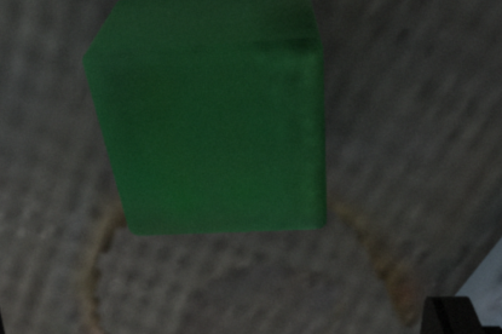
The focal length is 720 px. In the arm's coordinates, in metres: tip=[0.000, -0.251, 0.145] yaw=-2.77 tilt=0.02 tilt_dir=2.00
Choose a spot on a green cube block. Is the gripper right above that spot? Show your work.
Green cube block: at (253, 111)
Going straight down, the gripper lands at: (224, 176)
Error right in the picture ≈ 0.007 m
Error up in the picture ≈ 0.018 m
Picture right, in the arm's axes = (cos(yaw), sin(yaw)) = (cos(-2.77), sin(-2.77)) = (-0.932, -0.363)
Picture up, in the arm's axes = (-sin(yaw), cos(yaw)) = (0.363, -0.932)
Move = error right × picture right + error up × picture up = 0.007 × (-0.932, -0.363) + 0.018 × (0.363, -0.932) = (0.000, -0.019) m
New position = tip + move = (0.000, -0.251) + (0.000, -0.019) = (0.000, -0.270) m
Distance to move = √(0.000² + (-0.019)²) = 0.019 m
Lined up (within 0.02 m)? 0.019 < 0.02, so yes
